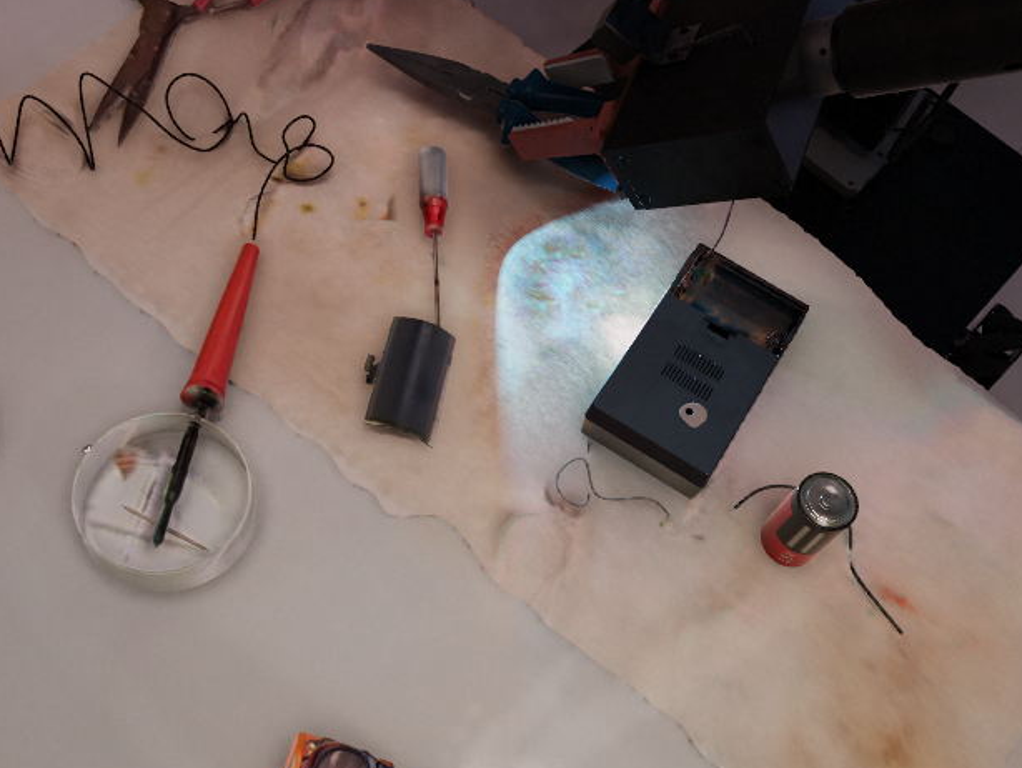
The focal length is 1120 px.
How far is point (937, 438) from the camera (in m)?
0.638
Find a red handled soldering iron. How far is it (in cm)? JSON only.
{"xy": [232, 312], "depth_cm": 60.5}
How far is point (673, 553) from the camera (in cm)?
59.3
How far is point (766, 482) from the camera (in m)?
0.616
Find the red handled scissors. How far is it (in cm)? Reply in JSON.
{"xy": [160, 32], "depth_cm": 68.9}
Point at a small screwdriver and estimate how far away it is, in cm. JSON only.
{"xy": [433, 187], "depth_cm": 65.1}
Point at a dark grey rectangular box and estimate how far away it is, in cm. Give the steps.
Pixel: (694, 385)
Edges: (637, 334), (753, 405)
Size in the image = sqrt((753 - 637)^2 + (405 - 334)^2) = 136 px
Real size ≈ 7.3 cm
Depth = focal length * real size / size in the image = 1120 * 7.3 / 136 = 60.1 cm
